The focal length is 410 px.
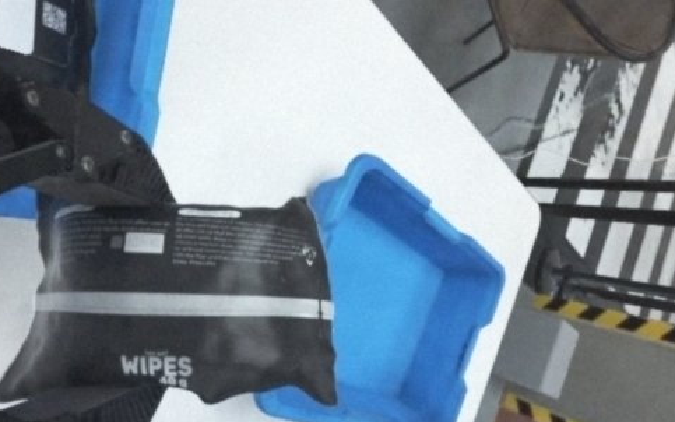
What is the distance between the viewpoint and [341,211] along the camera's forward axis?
34.2 centimetres

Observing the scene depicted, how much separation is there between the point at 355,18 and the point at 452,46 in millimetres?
1515

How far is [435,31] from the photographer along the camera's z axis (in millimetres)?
1715

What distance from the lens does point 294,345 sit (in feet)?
0.496

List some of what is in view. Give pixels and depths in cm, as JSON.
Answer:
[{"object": "black packet", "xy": [232, 281], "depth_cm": 14.8}, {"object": "chair", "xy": [607, 18], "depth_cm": 132.3}]

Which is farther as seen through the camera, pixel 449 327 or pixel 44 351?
pixel 449 327

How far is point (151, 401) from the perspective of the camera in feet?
0.493

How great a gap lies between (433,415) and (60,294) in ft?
1.592

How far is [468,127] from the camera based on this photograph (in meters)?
0.595

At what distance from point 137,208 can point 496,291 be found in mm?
492

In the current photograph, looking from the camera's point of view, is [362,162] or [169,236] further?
[362,162]

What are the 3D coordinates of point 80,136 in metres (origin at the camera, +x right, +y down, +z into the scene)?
(-0.074, -0.021, 0.116)

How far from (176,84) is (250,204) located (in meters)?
0.118

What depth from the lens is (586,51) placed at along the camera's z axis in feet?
4.153

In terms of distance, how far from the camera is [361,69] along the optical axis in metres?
0.451

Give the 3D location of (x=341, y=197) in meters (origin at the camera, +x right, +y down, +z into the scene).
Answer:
(0.003, -0.011, 0.342)

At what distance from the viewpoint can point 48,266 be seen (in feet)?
0.545

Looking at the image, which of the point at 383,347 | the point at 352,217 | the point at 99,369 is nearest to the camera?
the point at 99,369
